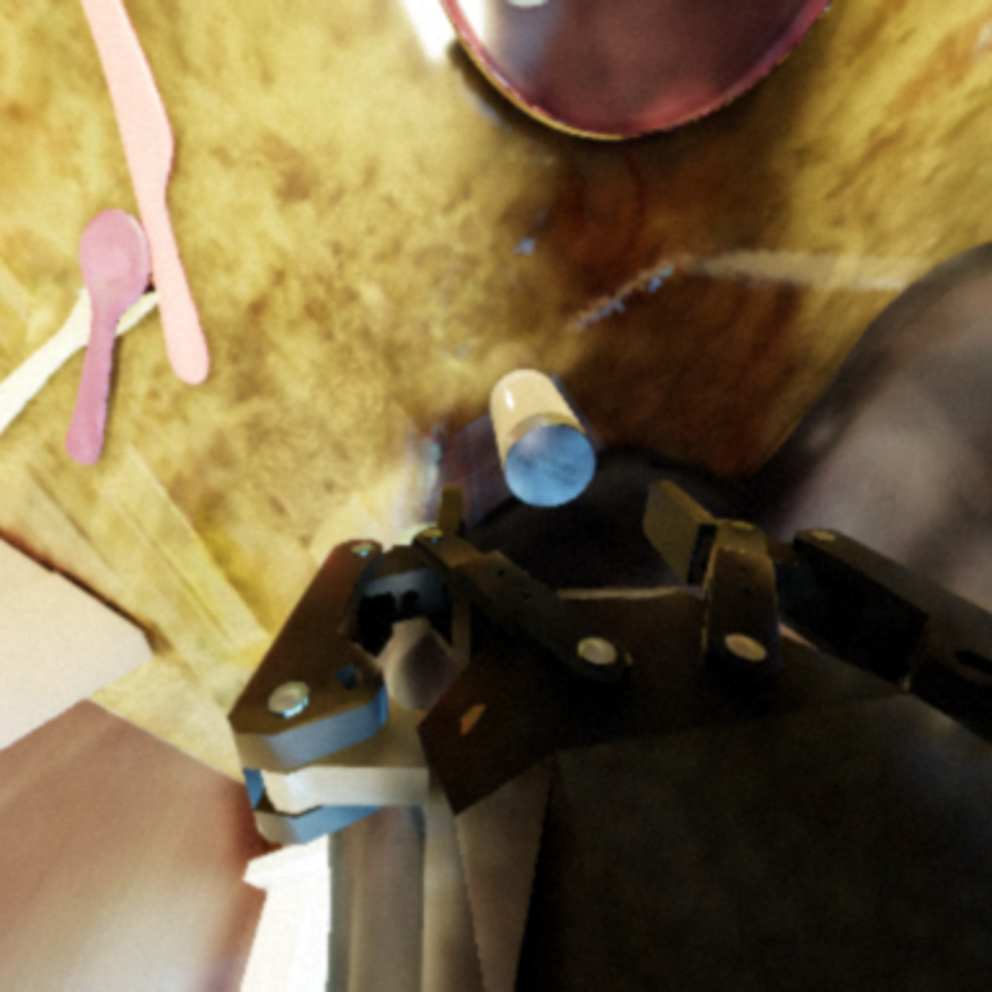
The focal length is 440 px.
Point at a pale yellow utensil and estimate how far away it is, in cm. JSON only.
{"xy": [3, 412], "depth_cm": 26.5}
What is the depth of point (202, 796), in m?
0.452
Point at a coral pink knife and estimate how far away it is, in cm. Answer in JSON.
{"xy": [127, 65], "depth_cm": 19.1}
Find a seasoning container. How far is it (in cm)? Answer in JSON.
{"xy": [523, 393], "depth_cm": 23.2}
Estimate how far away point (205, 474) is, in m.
0.298
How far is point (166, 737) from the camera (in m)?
0.444
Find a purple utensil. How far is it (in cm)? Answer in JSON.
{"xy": [130, 264], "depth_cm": 22.7}
